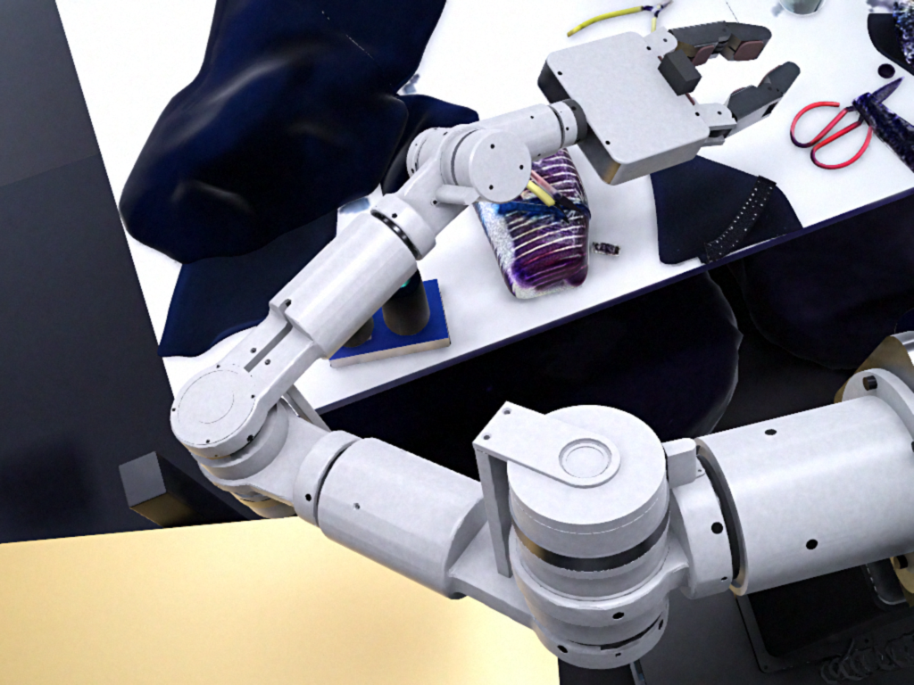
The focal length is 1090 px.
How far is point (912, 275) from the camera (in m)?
1.95
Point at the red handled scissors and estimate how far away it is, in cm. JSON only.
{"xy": [815, 105], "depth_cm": 144.6}
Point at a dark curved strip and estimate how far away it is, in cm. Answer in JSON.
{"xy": [899, 143], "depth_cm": 142.2}
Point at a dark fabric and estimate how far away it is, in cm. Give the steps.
Pixel: (703, 222)
Opposite edges: (657, 226), (775, 182)
Span in the image = √((775 − 657)² + (226 − 182)²) = 126 px
True span ≈ 16.5 cm
Distance = focal length × true span / span in the image = 1090 × 16.5 / 126 = 142.7 cm
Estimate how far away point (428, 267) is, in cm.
138.5
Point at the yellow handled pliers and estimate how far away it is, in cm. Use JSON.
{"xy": [668, 4], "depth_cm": 151.2}
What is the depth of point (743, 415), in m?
2.09
